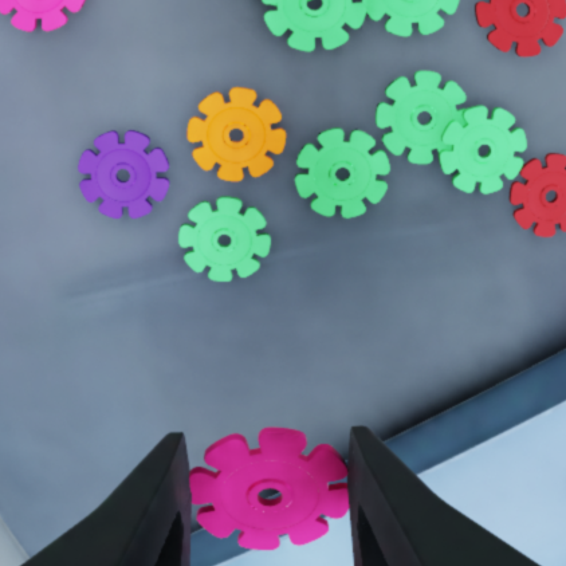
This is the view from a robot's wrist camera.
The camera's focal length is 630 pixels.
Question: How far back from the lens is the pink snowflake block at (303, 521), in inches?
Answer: Roughly 4.7 inches.

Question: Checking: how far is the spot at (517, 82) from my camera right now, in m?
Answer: Roughly 0.200 meters.

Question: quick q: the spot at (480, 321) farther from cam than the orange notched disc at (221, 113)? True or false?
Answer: True.

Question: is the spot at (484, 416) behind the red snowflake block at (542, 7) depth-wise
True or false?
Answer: True.

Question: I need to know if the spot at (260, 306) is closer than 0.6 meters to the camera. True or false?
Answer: True.

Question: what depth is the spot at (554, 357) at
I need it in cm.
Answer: Roughly 24.0 centimeters.

